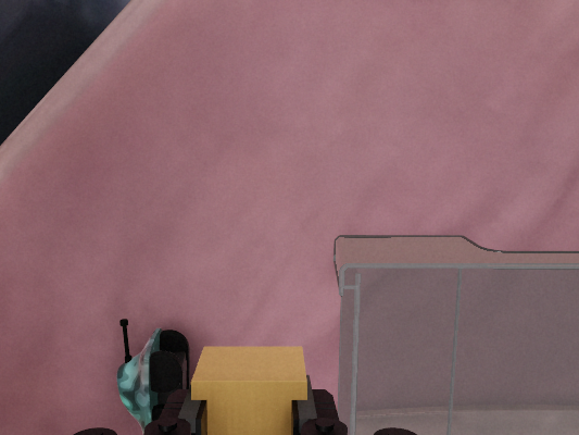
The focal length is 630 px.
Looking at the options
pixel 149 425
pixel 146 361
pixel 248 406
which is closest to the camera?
pixel 149 425

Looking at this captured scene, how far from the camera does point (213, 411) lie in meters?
0.185

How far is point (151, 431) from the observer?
0.162 m

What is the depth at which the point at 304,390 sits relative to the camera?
0.185m

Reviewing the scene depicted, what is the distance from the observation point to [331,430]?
0.164 meters

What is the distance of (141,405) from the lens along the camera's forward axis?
11.85 inches

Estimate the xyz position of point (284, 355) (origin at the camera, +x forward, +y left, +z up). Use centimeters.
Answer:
(20.8, 0.2, -4.6)

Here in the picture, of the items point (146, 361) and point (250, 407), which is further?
point (146, 361)

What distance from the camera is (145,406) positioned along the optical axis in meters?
0.299

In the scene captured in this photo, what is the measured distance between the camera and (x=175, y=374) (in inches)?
11.78

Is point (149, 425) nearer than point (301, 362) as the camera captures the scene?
Yes

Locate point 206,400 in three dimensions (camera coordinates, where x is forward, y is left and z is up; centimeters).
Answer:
(18.5, 2.4, -5.4)

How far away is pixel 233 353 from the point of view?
0.685 ft

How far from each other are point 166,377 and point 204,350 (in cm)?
9.8

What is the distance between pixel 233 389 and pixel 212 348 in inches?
1.26

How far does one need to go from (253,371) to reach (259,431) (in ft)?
0.058
